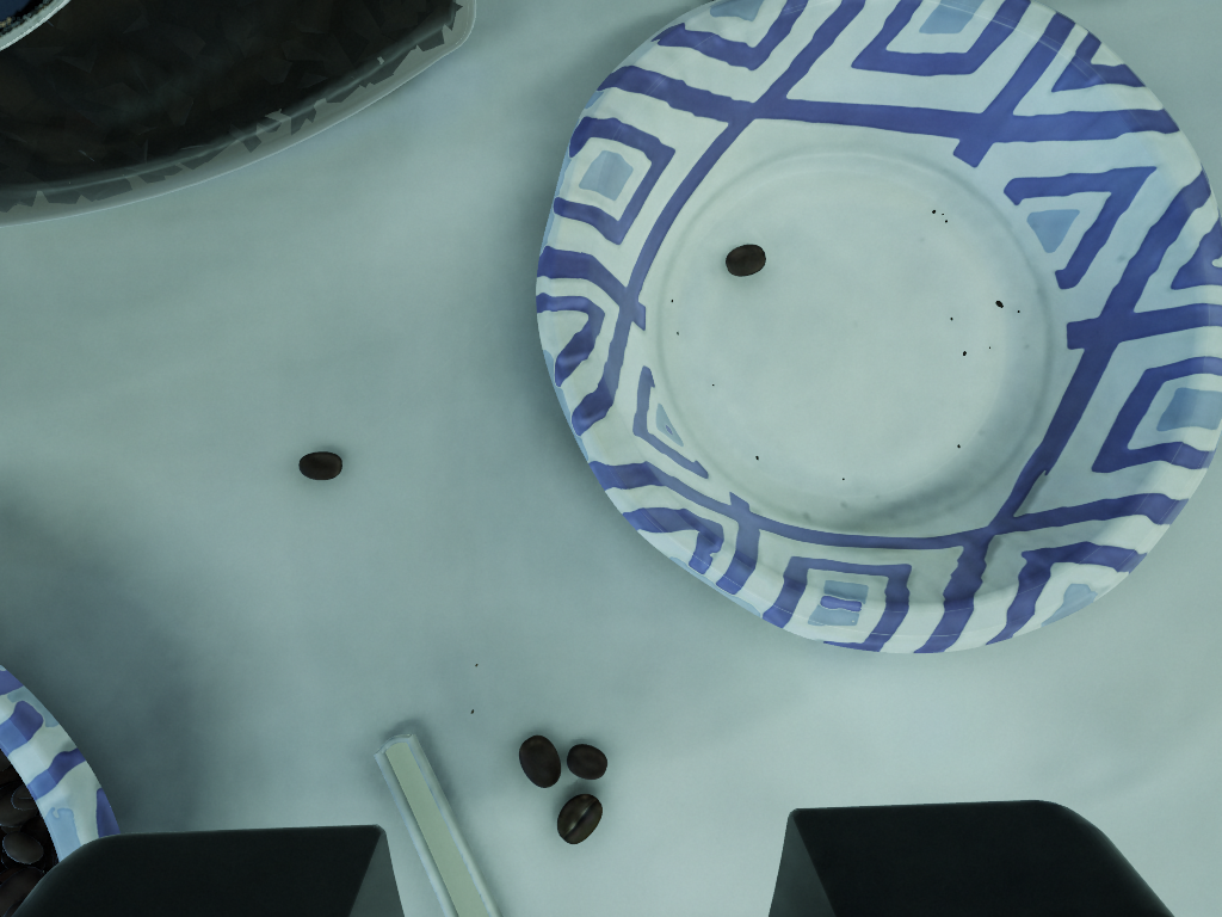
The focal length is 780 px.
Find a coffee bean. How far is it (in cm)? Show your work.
Position in the image: (580, 816)
Edge pixels: (559, 836), (597, 798)
Span in the image = sqrt((597 - 559)^2 + (836 - 798)^2) = 54 px
Physical span ≈ 1.2 cm
Depth = focal length * physical span / span in the image = 780 * 1.2 / 54 = 17.3 cm
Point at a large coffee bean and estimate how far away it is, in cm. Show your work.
Position in the image: (539, 750)
Edge pixels: (528, 738), (552, 785)
Span in the image = sqrt((552 - 528)^2 + (785 - 738)^2) = 53 px
Physical span ≈ 1.2 cm
Depth = focal length * physical span / span in the image = 780 * 1.2 / 53 = 17.7 cm
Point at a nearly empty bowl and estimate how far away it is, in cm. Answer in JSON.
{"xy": [1053, 319], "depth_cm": 19.6}
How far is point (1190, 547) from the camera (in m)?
0.198
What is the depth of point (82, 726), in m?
0.183
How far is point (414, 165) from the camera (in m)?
0.201
